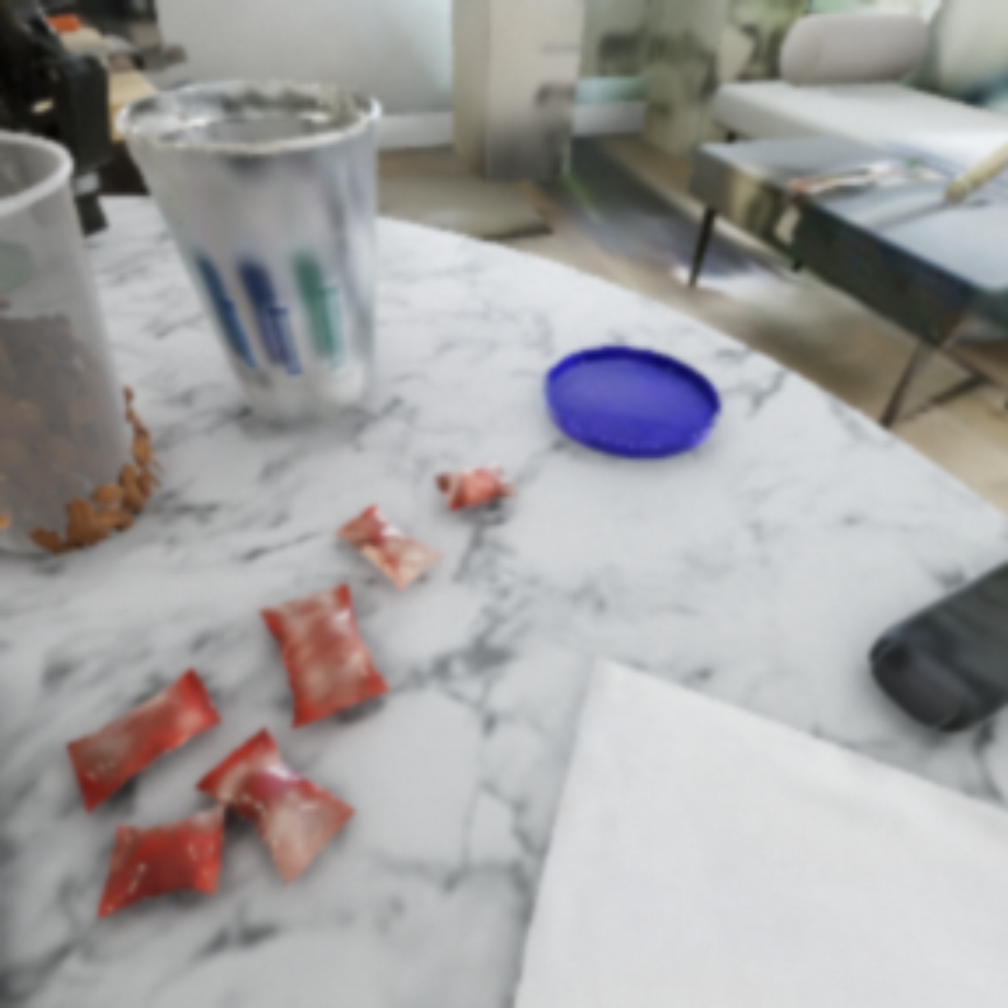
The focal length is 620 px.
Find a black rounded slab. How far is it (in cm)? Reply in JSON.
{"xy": [936, 652], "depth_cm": 19.5}
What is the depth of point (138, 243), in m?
0.45
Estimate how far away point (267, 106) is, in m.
0.27
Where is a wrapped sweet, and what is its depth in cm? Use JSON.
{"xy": [162, 722], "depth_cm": 18.3}
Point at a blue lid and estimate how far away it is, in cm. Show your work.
Position in the image: (603, 411)
Opposite edges: (543, 402), (720, 402)
Size in pixels = 720 − 543 = 177 px
Actual size ≈ 8.9 cm
Distance = focal length × actual size / size in pixels = 620 × 8.9 / 177 = 31.2 cm
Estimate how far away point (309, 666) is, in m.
0.20
